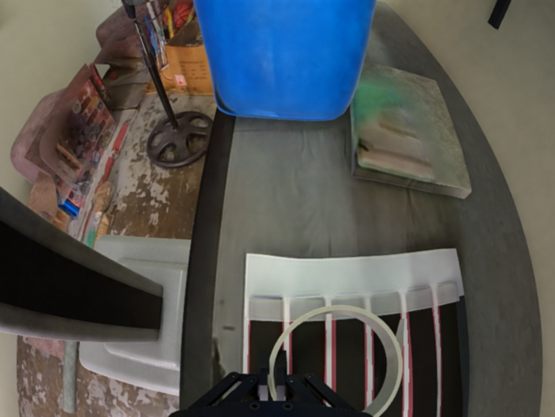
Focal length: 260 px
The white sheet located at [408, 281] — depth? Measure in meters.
0.210 meters

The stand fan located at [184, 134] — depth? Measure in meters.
1.292 meters

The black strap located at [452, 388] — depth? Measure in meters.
0.157 meters

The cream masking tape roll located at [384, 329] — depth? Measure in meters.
0.140 meters

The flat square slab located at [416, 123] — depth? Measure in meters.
0.282 meters

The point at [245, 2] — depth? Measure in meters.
0.157 meters

